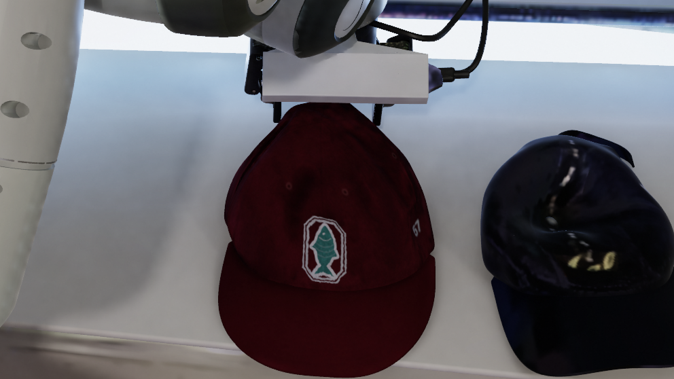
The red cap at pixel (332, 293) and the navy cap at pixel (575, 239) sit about 21 cm from each other.
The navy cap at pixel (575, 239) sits 128 cm from the camera.
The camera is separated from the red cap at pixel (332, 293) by 126 cm.
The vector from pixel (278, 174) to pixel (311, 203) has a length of 4 cm.
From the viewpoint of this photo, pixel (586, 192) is 134 cm away.
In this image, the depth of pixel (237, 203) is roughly 128 cm.
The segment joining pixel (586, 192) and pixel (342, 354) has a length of 28 cm.
